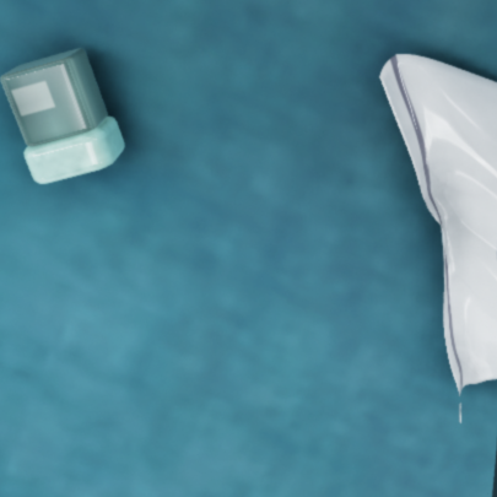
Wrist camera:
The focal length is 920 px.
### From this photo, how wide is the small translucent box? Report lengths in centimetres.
about 2.6 centimeters

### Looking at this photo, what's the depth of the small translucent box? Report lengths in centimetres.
about 26.1 centimeters

